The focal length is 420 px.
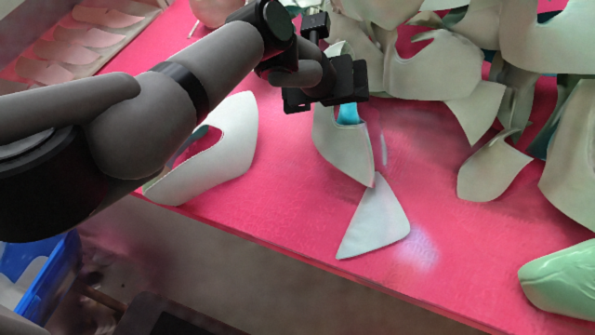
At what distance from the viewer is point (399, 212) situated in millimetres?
612

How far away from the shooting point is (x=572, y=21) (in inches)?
18.88

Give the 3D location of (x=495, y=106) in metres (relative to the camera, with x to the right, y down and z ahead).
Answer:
(0.275, -0.085, 0.582)

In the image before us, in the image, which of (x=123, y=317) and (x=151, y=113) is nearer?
(x=151, y=113)

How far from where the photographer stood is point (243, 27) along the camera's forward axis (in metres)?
0.433

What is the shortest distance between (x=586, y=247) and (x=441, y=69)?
0.942 ft

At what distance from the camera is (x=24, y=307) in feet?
2.784

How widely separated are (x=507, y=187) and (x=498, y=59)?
0.623ft

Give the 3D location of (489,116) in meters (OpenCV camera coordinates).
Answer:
(0.267, -0.070, 0.582)

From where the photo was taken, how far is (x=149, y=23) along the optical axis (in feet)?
3.466

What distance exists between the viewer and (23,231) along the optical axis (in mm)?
284

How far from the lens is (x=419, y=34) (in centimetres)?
64.3

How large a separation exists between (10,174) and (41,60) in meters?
0.961

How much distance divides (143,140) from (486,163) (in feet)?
1.543

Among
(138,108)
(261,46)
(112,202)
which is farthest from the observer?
(261,46)

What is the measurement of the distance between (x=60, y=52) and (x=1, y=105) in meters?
0.915

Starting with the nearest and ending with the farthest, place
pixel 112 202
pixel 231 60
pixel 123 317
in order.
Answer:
1. pixel 112 202
2. pixel 231 60
3. pixel 123 317

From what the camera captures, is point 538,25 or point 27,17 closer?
point 538,25

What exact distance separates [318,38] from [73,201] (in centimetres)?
43.6

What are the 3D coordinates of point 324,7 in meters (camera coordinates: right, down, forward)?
(0.049, -0.285, 0.749)

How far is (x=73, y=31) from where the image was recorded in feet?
3.611

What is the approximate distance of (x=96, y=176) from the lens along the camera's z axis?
1.025 feet

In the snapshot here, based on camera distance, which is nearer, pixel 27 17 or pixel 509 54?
pixel 509 54
